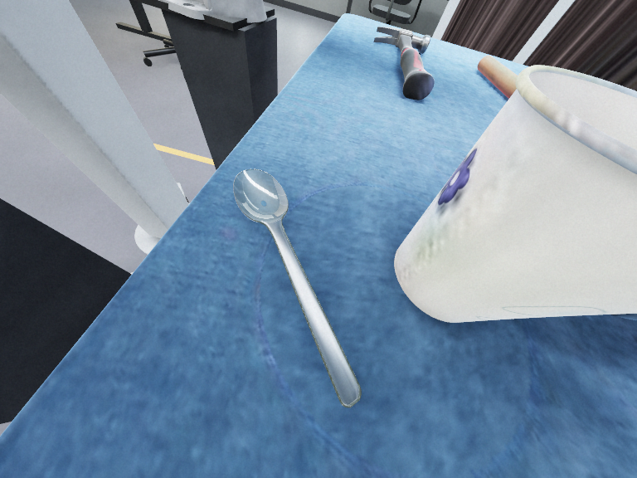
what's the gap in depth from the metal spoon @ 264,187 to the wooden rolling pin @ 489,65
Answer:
24.7 cm
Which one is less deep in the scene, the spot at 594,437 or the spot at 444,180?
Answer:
the spot at 594,437
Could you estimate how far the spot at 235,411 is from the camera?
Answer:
6.9 cm
